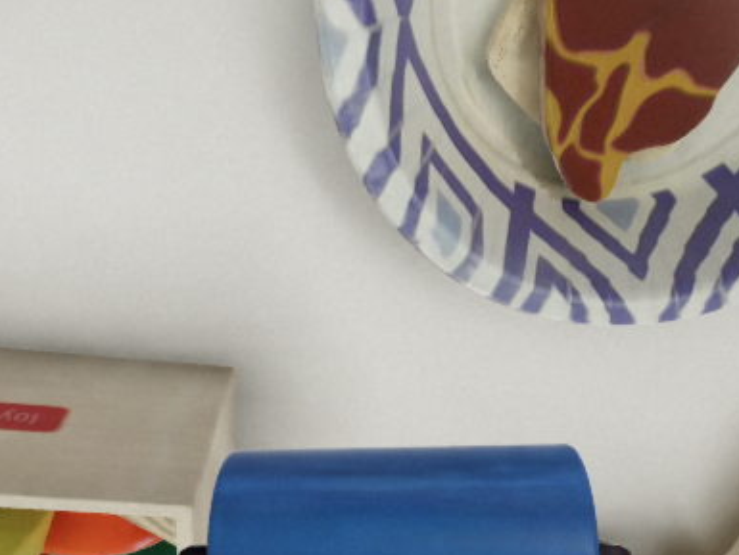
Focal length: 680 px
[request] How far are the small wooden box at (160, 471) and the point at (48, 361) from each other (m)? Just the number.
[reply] 0.063
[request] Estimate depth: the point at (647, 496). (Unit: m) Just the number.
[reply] 0.253
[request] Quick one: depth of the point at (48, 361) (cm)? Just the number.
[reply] 21.8
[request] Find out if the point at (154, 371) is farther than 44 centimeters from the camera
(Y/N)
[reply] N.
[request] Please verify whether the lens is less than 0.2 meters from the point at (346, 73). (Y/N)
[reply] Y.
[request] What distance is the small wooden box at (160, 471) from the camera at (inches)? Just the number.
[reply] 7.1
